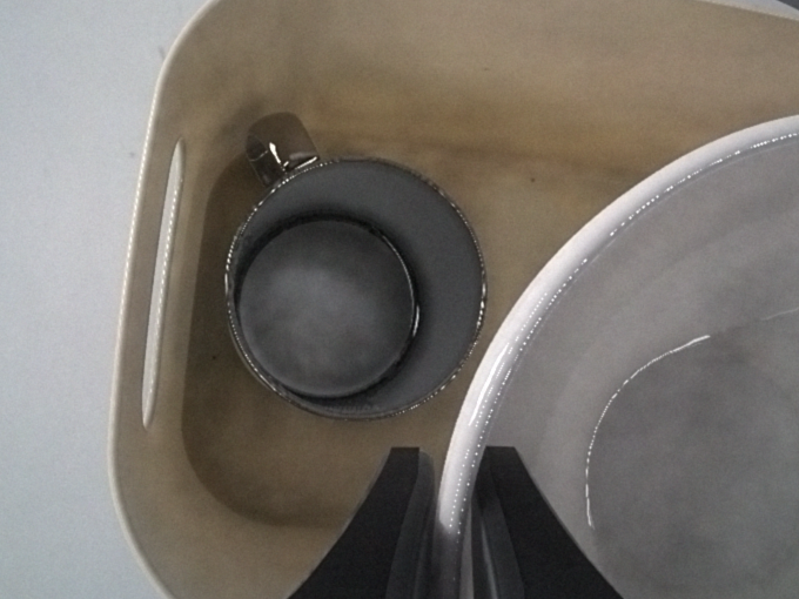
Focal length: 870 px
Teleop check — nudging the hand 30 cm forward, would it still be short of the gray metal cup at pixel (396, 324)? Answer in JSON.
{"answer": false}
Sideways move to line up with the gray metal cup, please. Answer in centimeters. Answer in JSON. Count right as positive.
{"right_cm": -2.0}
